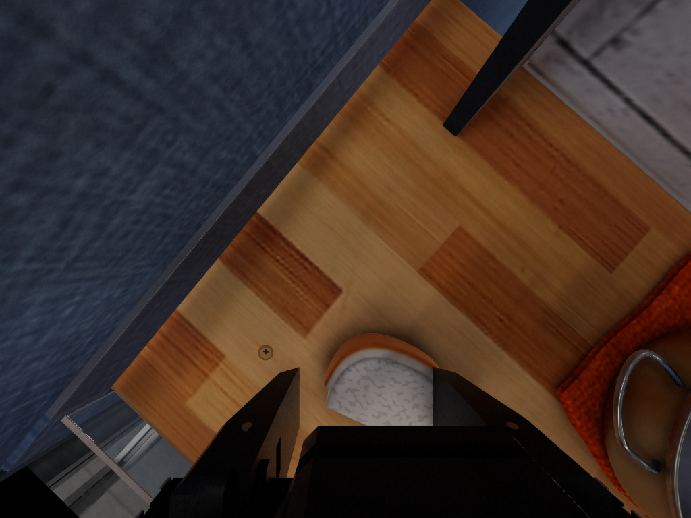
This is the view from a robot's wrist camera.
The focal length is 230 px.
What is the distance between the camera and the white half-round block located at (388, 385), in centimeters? 9.8 cm
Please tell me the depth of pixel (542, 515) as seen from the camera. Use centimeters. 2.0 cm
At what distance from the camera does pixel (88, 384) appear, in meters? 0.098 m
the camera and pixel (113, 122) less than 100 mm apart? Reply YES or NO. YES
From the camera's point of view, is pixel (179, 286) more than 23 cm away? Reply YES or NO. NO
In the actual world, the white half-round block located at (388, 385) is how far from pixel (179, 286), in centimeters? 10.3 cm
